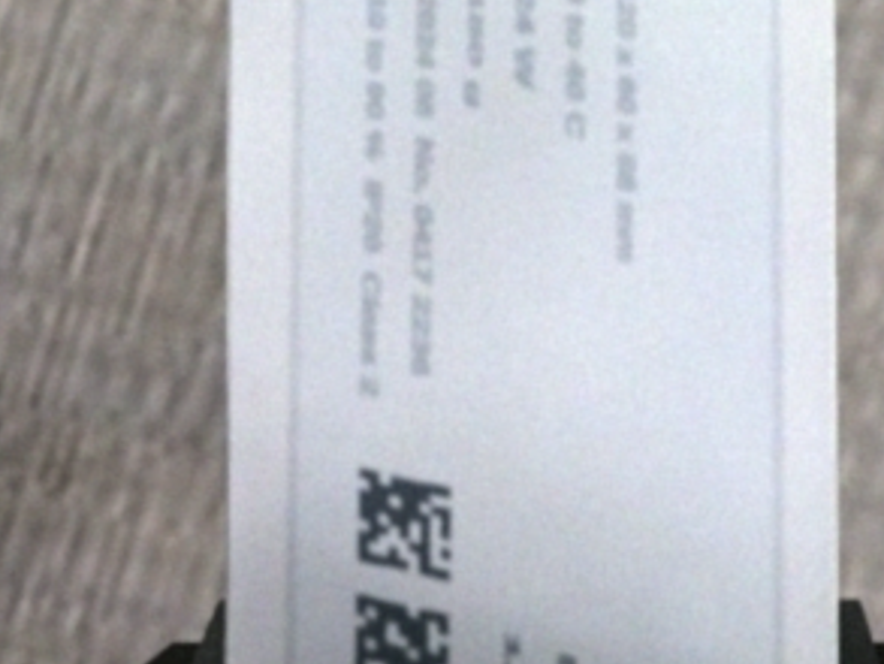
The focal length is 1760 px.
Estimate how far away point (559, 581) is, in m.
0.173
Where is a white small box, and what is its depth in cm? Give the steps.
Position in the image: (457, 357)
Edges: (226, 328), (834, 328)
Size in pixels = 834 - 226 = 608 px
Actual size ≈ 6.1 cm
Depth = focal length · actual size / size in pixels = 1760 · 6.1 / 608 = 17.7 cm
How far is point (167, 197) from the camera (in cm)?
34.8
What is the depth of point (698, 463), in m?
0.174
